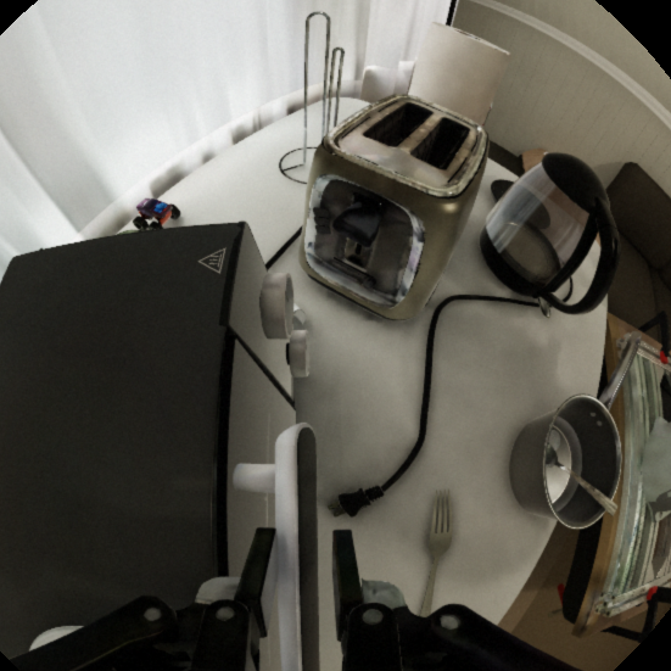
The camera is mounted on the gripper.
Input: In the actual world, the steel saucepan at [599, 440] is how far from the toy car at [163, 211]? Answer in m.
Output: 0.672m
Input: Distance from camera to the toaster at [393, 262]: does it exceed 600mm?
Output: nope
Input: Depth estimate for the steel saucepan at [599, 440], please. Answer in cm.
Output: 27.5cm
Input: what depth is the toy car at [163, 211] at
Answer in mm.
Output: 362mm
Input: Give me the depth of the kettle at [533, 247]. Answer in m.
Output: 0.334m
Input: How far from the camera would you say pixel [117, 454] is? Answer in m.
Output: 0.100m
